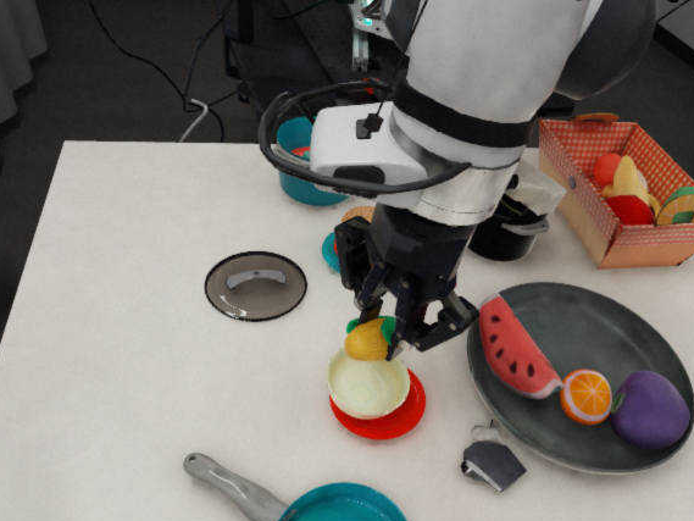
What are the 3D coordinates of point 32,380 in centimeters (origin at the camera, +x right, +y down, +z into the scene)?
(-28.4, 11.1, 57.2)

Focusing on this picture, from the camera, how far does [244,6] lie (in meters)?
1.032

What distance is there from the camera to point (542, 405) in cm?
57.8

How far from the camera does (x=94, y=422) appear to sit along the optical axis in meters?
0.543

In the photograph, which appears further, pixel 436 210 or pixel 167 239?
pixel 167 239

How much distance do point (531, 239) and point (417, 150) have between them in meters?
0.446

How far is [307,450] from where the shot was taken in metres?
0.533

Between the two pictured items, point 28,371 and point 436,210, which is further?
point 28,371

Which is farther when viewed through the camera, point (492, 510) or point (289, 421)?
point (289, 421)

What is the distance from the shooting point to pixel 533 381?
0.546 meters

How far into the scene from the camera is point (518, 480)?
1.711ft

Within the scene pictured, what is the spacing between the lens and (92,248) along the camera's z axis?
0.709 meters

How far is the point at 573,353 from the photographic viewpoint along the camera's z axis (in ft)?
2.084

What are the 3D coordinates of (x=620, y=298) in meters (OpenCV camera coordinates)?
(0.363, 0.050, 0.721)

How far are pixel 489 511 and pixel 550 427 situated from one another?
0.114m

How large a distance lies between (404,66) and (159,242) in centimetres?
57.7

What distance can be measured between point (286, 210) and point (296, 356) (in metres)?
0.249
